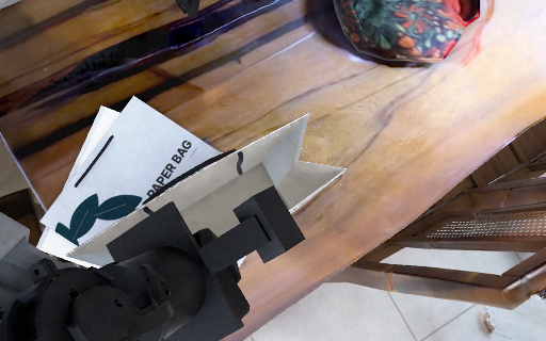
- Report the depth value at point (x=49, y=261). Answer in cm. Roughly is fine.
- 26 centimetres.
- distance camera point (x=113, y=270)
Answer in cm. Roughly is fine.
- 32 centimetres.
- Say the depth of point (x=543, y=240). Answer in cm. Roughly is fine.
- 71 centimetres.
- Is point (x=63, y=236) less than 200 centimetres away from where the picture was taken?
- Yes.
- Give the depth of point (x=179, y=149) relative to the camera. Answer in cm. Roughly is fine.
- 85 centimetres.
